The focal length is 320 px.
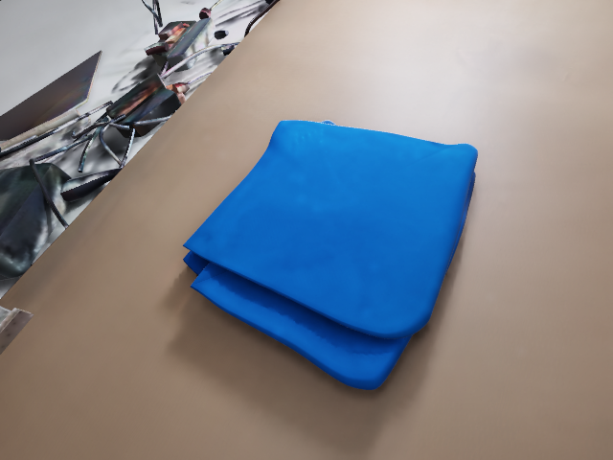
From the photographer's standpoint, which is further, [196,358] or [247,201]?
[247,201]

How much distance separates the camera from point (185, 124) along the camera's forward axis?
1.253 ft

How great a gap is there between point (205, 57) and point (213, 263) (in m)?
0.373

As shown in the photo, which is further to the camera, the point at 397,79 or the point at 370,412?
the point at 397,79

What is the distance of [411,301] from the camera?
0.209m

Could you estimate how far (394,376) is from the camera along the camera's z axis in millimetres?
212

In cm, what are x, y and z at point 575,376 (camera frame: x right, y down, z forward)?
(16.2, 8.8, 19.6)

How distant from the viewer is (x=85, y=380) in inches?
9.68

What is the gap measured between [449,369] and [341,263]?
0.318 feet

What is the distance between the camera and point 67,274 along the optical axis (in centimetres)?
30.0

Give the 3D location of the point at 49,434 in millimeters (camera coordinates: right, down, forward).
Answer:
(-183, 146, 231)

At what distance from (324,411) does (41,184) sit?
0.353 meters

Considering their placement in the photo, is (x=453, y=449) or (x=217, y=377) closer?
(x=453, y=449)

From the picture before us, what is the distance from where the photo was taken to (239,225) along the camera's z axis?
0.262 m

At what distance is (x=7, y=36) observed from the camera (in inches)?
25.52

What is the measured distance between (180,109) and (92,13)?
44.8 cm

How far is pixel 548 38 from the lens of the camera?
349mm
